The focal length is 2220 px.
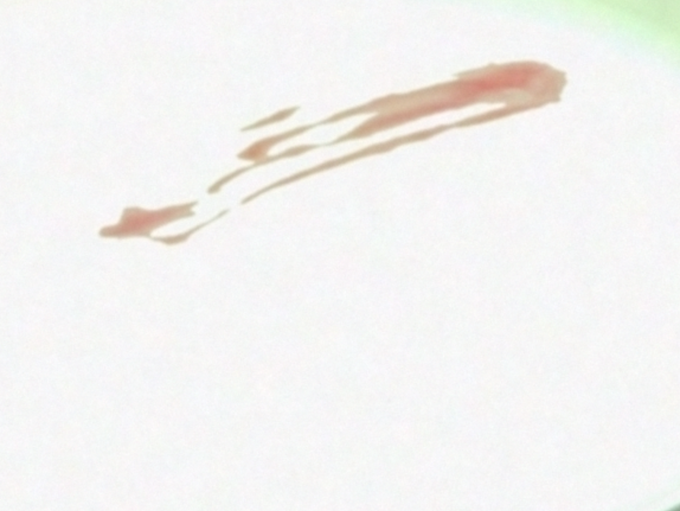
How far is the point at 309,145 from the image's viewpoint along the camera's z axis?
0.32 meters

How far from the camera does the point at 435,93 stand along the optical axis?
326mm

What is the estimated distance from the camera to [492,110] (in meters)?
0.32

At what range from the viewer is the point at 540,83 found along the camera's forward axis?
12.83 inches

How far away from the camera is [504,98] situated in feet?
1.06

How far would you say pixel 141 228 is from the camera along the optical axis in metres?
0.30

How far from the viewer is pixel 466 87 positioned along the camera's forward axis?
1.072 feet

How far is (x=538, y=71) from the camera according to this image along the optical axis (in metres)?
0.33
